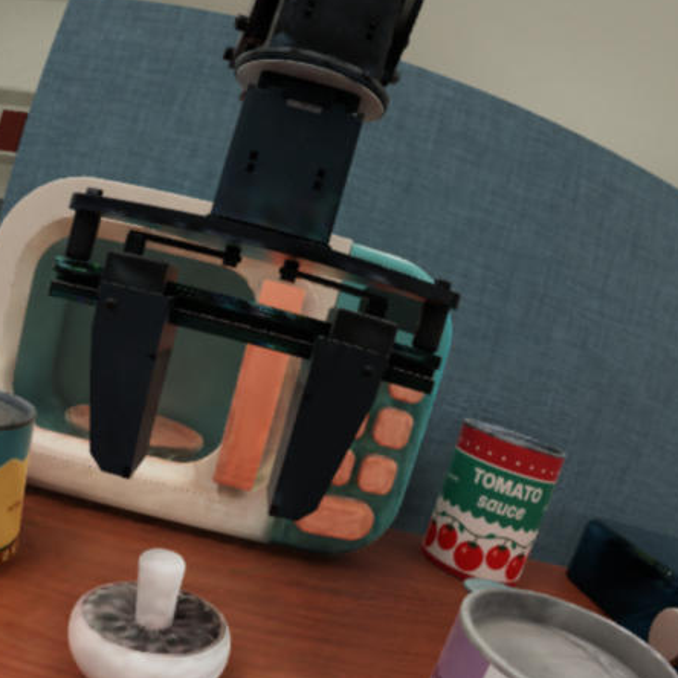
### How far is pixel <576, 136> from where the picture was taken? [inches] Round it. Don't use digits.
Sixteen inches.

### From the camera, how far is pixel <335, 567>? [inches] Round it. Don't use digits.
Eleven inches.

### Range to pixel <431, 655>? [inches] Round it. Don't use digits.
Eight inches.

